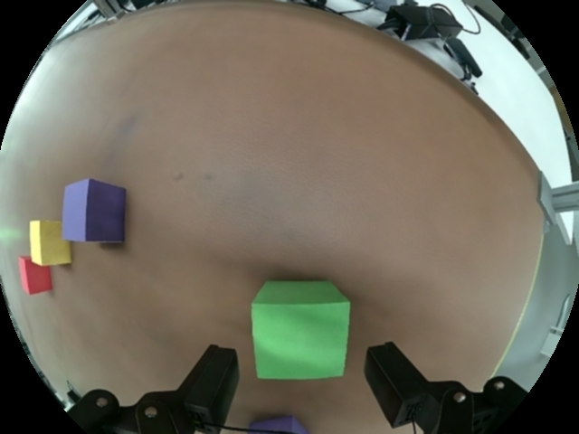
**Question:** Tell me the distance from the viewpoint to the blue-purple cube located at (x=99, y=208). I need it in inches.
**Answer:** Close to 5.5 inches.

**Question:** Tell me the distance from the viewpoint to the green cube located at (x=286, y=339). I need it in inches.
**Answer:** Close to 4.4 inches.

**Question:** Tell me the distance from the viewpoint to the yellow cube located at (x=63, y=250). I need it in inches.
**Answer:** Close to 6.4 inches.

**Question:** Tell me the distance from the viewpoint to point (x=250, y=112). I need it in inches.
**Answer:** Close to 7.3 inches.

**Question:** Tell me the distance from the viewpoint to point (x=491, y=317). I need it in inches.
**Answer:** Close to 6.5 inches.

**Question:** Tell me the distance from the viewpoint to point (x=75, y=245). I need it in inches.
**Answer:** Close to 7.0 inches.

